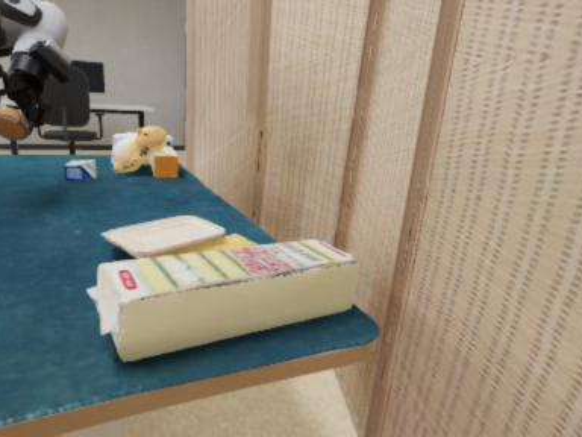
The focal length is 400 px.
How long would a straight line from the white rectangular container at (x=155, y=237) to the yellow plush toy at (x=126, y=155) be? [centimetres] Tell me briefly. Answer: Straight line: 68.1 cm.
Depth-wise, how much farther is the yellow plush toy at (x=126, y=155) than the spot at (x=297, y=366)? [centimetres] Tell me briefly. Answer: It's 79.0 cm deeper.
Identify whichever of the spot at (x=41, y=325) and the white rectangular container at (x=155, y=237) lies farther from the camera. Tell me briefly. Answer: That's the white rectangular container at (x=155, y=237).
Guess how far the spot at (x=122, y=416) is from the lens. [centimetres] Tell me briefly. Answer: The depth is 37.2 cm.
Depth reading at the spot at (x=240, y=372)? [centimetres] Tell me briefly. Answer: Approximately 42.1 cm.
